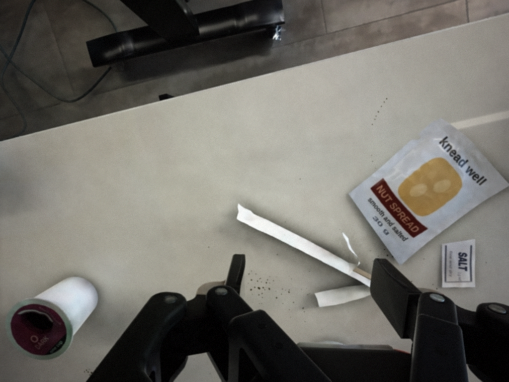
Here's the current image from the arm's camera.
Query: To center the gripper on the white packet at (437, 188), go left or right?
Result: right
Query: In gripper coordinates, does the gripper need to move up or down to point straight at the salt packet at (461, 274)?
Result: down
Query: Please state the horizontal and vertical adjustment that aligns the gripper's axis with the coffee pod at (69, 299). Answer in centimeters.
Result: left by 17.0, then down by 5.1
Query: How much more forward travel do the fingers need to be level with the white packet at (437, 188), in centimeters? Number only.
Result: 6.0
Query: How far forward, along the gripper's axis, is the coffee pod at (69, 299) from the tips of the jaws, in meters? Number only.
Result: 0.047
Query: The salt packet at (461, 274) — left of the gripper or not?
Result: Nope.
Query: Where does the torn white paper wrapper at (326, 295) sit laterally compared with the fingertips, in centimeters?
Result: right by 3.0
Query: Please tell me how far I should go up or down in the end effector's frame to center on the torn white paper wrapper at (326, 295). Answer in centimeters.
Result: down by 5.7
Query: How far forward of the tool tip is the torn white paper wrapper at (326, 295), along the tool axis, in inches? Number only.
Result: 2.5
